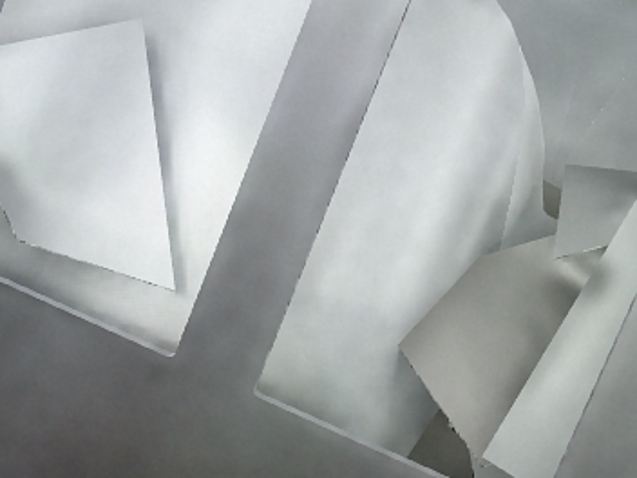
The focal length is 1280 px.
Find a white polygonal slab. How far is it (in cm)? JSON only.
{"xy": [98, 129], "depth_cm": 18.9}
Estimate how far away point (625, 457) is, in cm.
14.2
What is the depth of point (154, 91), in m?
0.20
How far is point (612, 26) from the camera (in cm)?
27.0
